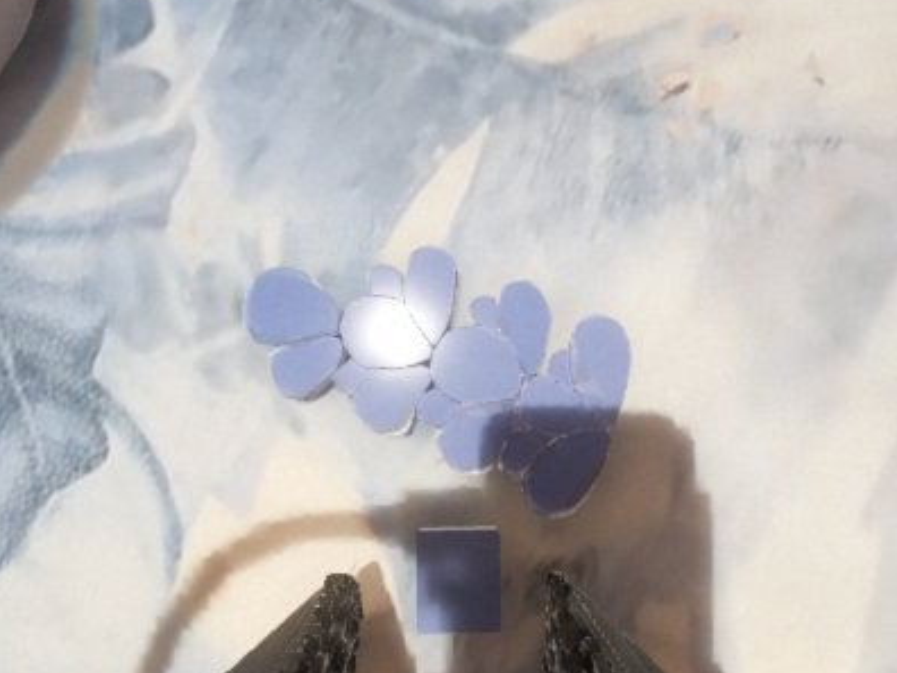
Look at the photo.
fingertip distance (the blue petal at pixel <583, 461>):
4.0 centimetres
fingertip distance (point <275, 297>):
7.3 centimetres
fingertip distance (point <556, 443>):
3.9 centimetres
